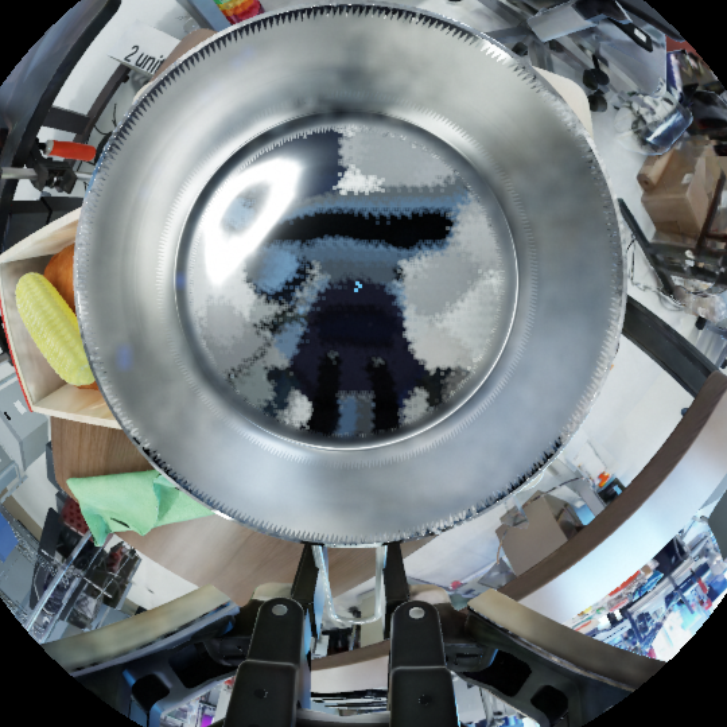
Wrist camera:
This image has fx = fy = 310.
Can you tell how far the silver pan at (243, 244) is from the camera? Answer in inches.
2.7

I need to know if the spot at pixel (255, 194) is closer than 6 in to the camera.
yes

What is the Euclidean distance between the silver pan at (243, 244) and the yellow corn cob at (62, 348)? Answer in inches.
5.3

